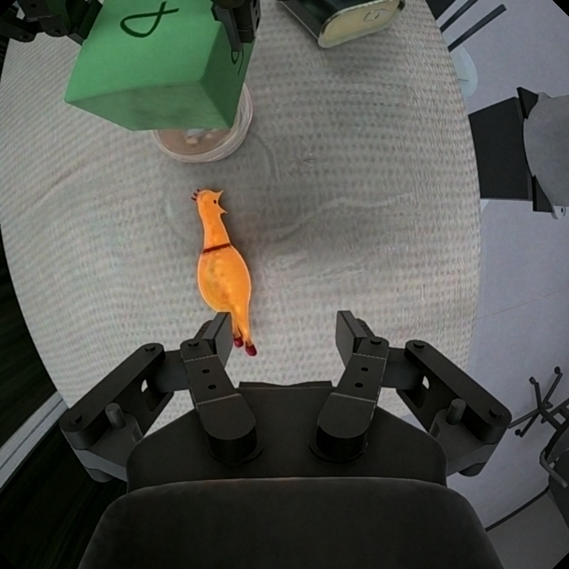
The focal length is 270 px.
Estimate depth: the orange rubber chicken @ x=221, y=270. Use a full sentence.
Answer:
The orange rubber chicken @ x=221, y=270 appears at a camera distance of 20.7 cm.
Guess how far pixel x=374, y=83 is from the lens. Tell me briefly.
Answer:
Pixel x=374, y=83 is at a depth of 20.0 cm.
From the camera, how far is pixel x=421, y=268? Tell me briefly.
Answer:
The depth of pixel x=421, y=268 is 25.1 cm.
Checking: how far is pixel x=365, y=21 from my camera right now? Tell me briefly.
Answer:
Along the camera's viewing axis, pixel x=365, y=21 is 15.7 cm out.
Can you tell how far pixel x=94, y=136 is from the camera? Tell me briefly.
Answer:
The depth at pixel x=94, y=136 is 20.5 cm.
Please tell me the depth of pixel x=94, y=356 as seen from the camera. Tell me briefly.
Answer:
The z-distance from the camera to pixel x=94, y=356 is 27.3 cm.
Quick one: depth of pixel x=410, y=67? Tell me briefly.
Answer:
Along the camera's viewing axis, pixel x=410, y=67 is 19.3 cm out.
